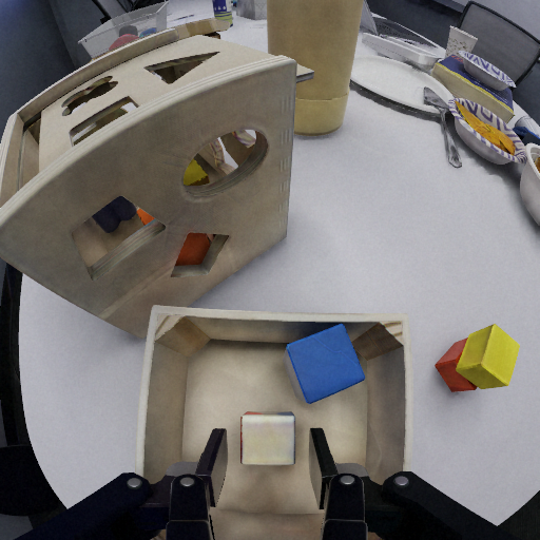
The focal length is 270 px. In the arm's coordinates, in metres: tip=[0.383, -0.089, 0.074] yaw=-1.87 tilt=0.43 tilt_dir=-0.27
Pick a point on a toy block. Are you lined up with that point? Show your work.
Toy block: pixel (266, 436)
Where the gripper would land: (268, 440)
Error right in the picture ≈ -0.001 m
Error up in the picture ≈ 0.003 m
Picture right, in the arm's axes = (cos(yaw), sin(yaw)) = (cos(-1.87), sin(-1.87)) = (-0.295, -0.956)
Picture up, in the arm's axes = (-sin(yaw), cos(yaw)) = (0.956, -0.295)
Move = error right · picture right + error up · picture up = -0.001 · (-0.295, -0.956) + 0.003 · (0.956, -0.295) = (0.003, 0.000) m
New position = tip + move = (0.383, -0.089) + (0.003, 0.000) = (0.386, -0.089) m
Distance to move = √(0.003² + 0.000²) = 0.003 m
Lined up (within 0.02 m)? 0.003 < 0.02, so yes
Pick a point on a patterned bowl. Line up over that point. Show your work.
Patterned bowl: pixel (470, 137)
Where the gripper would land: (268, 440)
Error right in the picture ≈ 0.278 m
Error up in the picture ≈ 0.307 m
Picture right, in the arm's axes = (cos(yaw), sin(yaw)) = (cos(-1.87), sin(-1.87)) = (-0.295, -0.956)
Picture up, in the arm's axes = (-sin(yaw), cos(yaw)) = (0.956, -0.295)
Move = error right · picture right + error up · picture up = 0.278 · (-0.295, -0.956) + 0.307 · (0.956, -0.295) = (0.211, -0.356) m
New position = tip + move = (0.383, -0.089) + (0.211, -0.356) = (0.594, -0.445) m
Distance to move = √(0.211² + (-0.356)²) = 0.414 m
Lined up before the move (within 0.02 m)? 0.414 ≥ 0.02, so no
